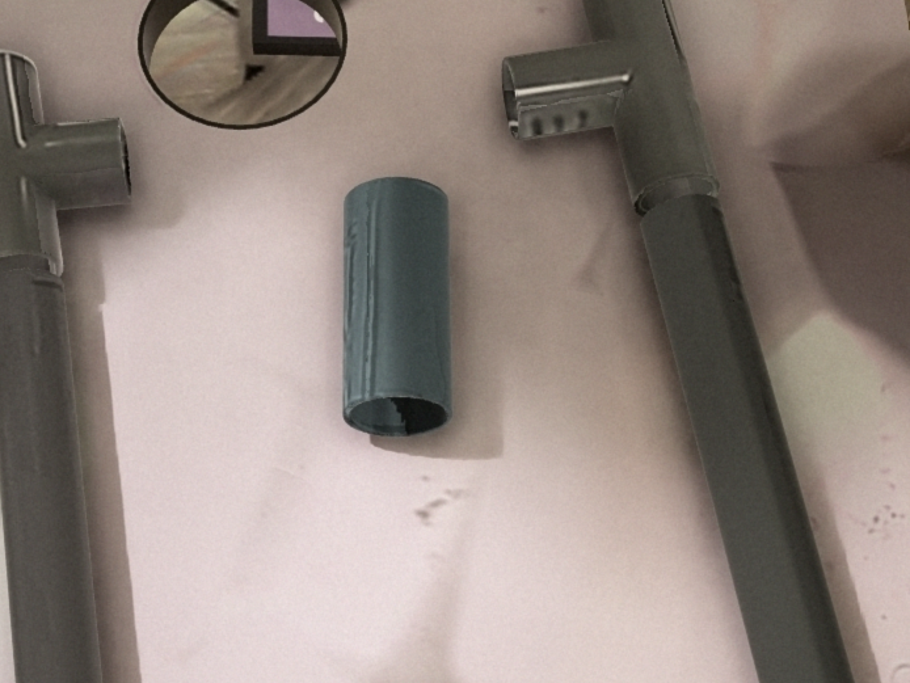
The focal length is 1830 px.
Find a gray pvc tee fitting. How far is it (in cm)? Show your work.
Location: (636, 5)
Edges: (507, 119), (689, 70)
Apparent size = √((689 − 507)² + (119 − 70)²) = 188 px
Actual size ≈ 6.8 cm
Distance from the camera = focal length × actual size / apparent size = 1830 × 6.8 / 188 = 66.2 cm
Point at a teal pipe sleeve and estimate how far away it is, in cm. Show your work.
Location: (399, 235)
Edges: (397, 177), (397, 436)
Apparent size = 436 − 177 = 259 px
Actual size ≈ 8.8 cm
Distance from the camera = focal length × actual size / apparent size = 1830 × 8.8 / 259 = 62.2 cm
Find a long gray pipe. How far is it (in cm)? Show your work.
Location: (801, 601)
Edges: (737, 599), (824, 576)
Apparent size = √((824 − 737)² + (599 − 576)²) = 90 px
Actual size ≈ 2.9 cm
Distance from the camera = focal length × actual size / apparent size = 1830 × 2.9 / 90 = 59.0 cm
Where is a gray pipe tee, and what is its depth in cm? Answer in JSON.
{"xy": [91, 168], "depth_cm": 63.6}
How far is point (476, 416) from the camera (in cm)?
63.4
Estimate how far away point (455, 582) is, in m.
0.612
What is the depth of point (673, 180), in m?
0.635
